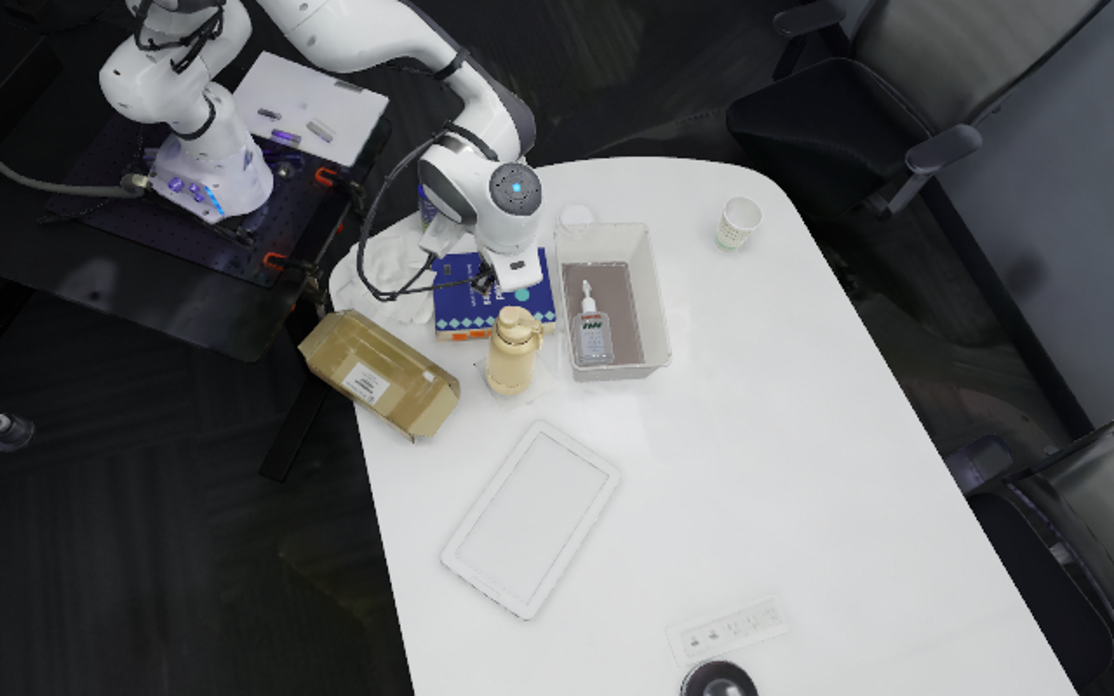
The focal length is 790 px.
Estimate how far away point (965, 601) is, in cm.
149.9
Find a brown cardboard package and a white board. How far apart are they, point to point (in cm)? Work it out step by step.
Brown cardboard package: at (392, 388), depth ≈ 149.3 cm
White board: at (267, 96), depth ≈ 163.5 cm
Offset in the image plane ≈ 66.2 cm
Depth offset = 163.5 - 149.3 = 14.2 cm
Total distance = sqrt(offset in the image plane^2 + depth offset^2) = sqrt(66.2^2 + 14.2^2) = 67.7 cm
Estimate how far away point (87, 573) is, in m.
2.007
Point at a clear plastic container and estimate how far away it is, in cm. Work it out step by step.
Pixel: (603, 246)
Edges: (601, 222), (623, 379)
Size in the image = sqrt((623 - 601)^2 + (379 - 222)^2) = 159 px
Physical size ≈ 32.9 cm
Depth = focal length * physical size / size in the image = 790 * 32.9 / 159 = 163.5 cm
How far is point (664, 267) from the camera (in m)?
1.748
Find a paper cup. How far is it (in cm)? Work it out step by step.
Pixel: (740, 225)
Edges: (715, 243), (754, 200)
Size in the image = sqrt((754 - 715)^2 + (243 - 200)^2) = 58 px
Physical size ≈ 12.6 cm
Depth = focal length * physical size / size in the image = 790 * 12.6 / 58 = 171.6 cm
